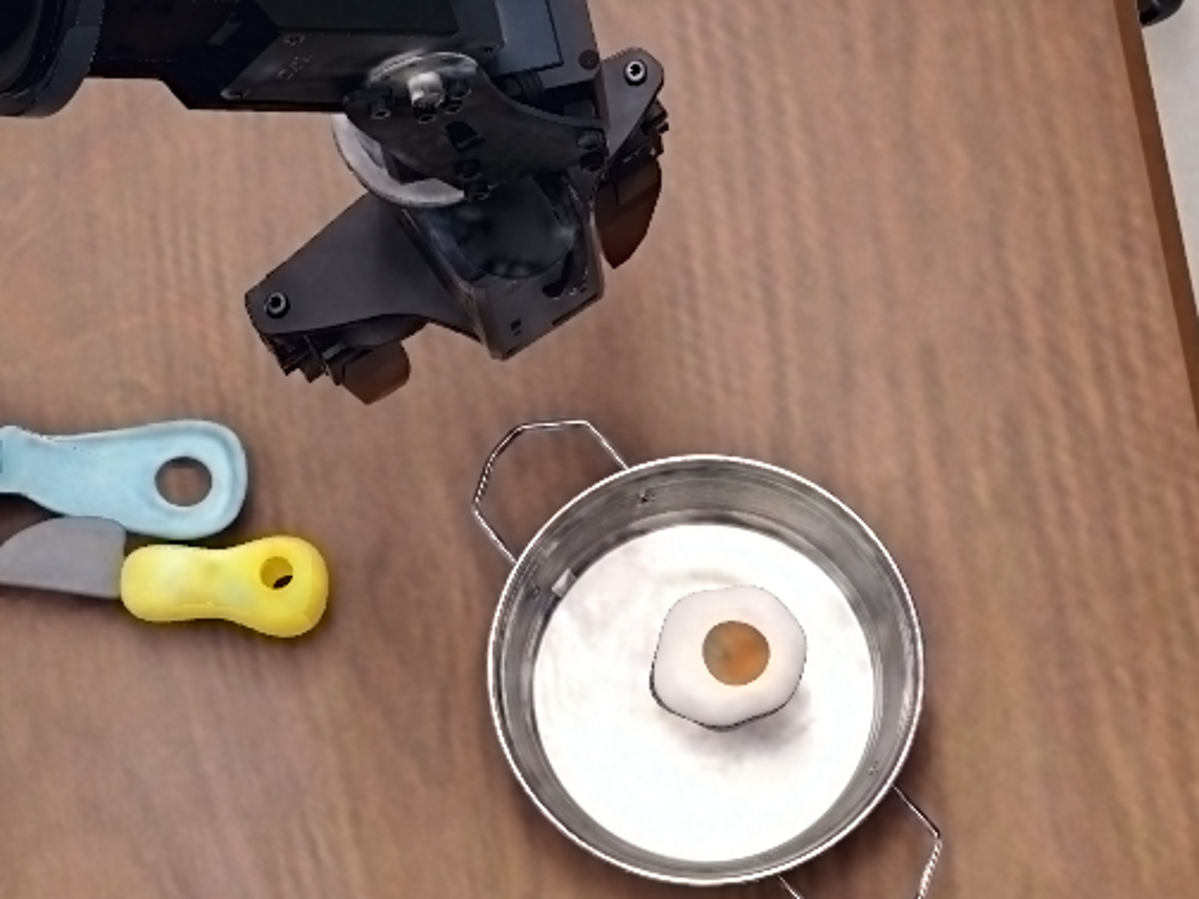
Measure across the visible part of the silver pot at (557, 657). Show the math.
True size ≈ 10.2 cm
Opposite edges: (488, 694), (924, 657)
Size in the image = √((924 − 488)² + (694 − 657)²) = 438 px
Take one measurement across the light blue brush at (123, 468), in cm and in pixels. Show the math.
True size ≈ 2.4 cm
Opposite edges: (123, 428), (123, 527)
Size in the image = 527 − 428 = 99 px
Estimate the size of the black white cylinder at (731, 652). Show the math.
True size ≈ 3.5 cm
Opposite edges: (706, 727), (754, 585)
Size in the image = √((754 − 706)² + (727 − 585)²) = 150 px
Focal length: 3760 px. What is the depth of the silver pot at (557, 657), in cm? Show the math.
Distance = focal length × true size / size in the image = 3760 × 10.2 / 438 = 87.6 cm
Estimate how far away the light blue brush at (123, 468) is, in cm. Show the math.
Distance = focal length × true size / size in the image = 3760 × 2.4 / 99 = 91.2 cm
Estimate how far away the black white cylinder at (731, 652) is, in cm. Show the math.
Distance = focal length × true size / size in the image = 3760 × 3.5 / 150 = 87.7 cm
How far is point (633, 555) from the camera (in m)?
0.905
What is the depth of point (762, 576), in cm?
90.6
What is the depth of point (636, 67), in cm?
80.0
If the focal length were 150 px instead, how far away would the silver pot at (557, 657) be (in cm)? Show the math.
Distance = focal length × true size / size in the image = 150 × 10.2 / 438 = 3.5 cm
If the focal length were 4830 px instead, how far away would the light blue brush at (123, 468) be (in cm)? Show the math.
Distance = focal length × true size / size in the image = 4830 × 2.4 / 99 = 117.1 cm
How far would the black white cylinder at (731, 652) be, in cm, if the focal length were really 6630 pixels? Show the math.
Distance = focal length × true size / size in the image = 6630 × 3.5 / 150 = 154.7 cm
